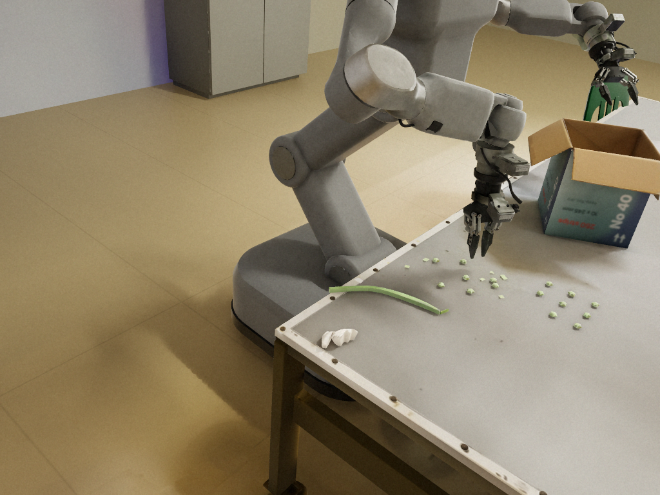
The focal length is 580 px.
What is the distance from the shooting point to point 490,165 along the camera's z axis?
44.81 inches

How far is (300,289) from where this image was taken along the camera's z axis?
5.398 feet

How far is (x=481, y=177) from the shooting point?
3.819 feet

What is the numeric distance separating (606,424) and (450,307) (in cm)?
35.0

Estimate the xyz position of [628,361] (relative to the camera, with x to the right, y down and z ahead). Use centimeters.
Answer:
(55.3, 21.2, 106.8)

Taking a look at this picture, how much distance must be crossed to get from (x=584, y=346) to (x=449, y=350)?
0.882 feet

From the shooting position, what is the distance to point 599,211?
139.0 cm

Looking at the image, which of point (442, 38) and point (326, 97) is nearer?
point (326, 97)

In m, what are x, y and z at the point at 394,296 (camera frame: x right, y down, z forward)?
(0.133, 0.101, 1.177)

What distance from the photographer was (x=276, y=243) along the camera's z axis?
1847 mm

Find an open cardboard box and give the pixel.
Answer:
[600, 176]

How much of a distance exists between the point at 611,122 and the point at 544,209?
101.6cm

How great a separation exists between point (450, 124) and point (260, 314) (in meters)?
0.89

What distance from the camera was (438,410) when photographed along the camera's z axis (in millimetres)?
930

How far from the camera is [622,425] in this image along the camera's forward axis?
93.6 cm

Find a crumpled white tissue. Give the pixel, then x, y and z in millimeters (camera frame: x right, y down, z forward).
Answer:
(337, 338), at (13, 163, 1027)

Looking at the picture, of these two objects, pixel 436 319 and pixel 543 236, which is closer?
pixel 436 319

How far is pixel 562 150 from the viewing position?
1341 mm

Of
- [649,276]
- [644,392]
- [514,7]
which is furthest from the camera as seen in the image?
[514,7]
